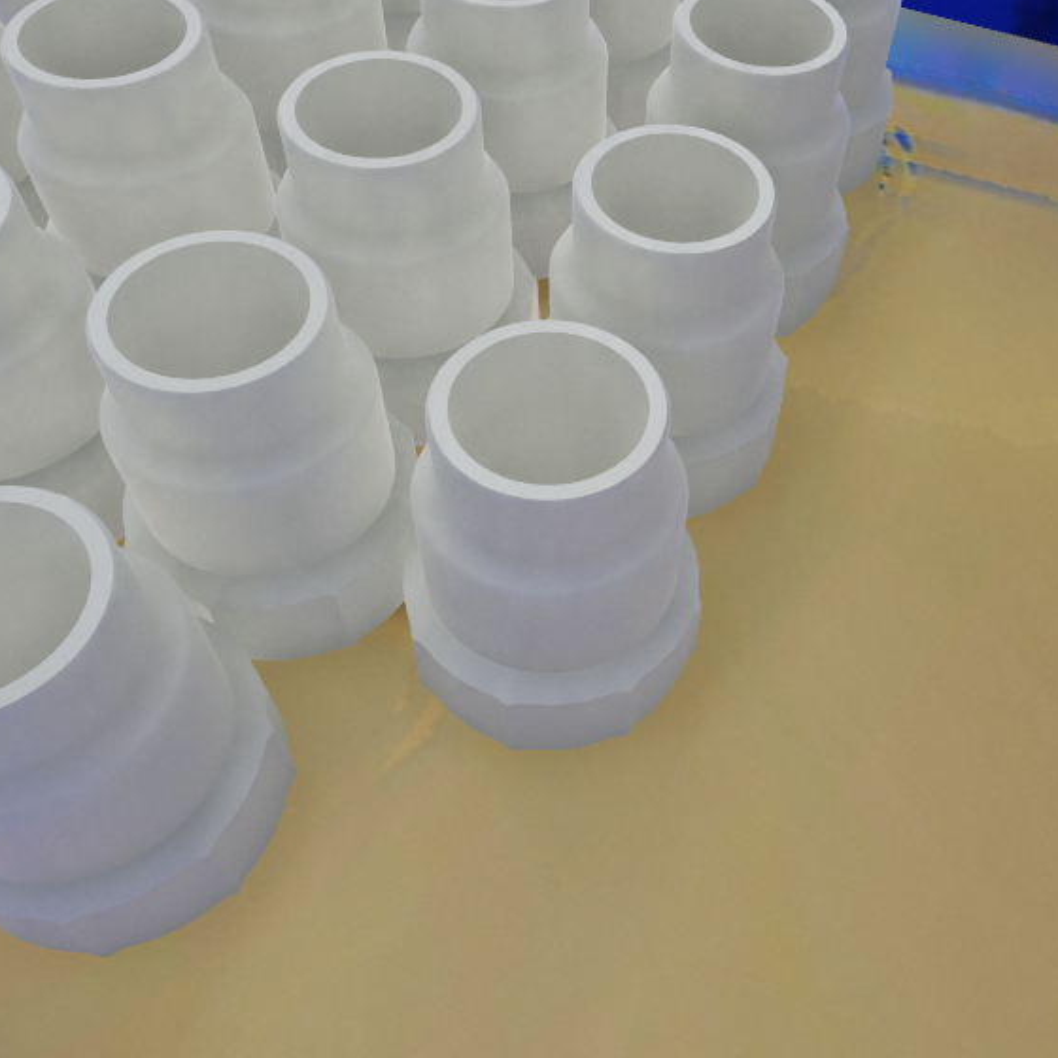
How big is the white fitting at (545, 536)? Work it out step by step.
Physical size ≈ 6.2 cm
Edge pixels: (519, 323), (572, 748)
Size in the image = sqrt((572 - 519)^2 + (748 - 323)^2) = 428 px
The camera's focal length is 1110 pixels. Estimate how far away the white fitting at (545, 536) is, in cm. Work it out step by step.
Depth = focal length * physical size / size in the image = 1110 * 6.2 / 428 = 16.1 cm
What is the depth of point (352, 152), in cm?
18.5
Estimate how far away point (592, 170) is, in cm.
16.3
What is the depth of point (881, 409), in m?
0.213
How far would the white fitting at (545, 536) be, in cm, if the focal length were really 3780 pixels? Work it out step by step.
Depth = focal length * physical size / size in the image = 3780 * 6.2 / 428 = 54.8 cm
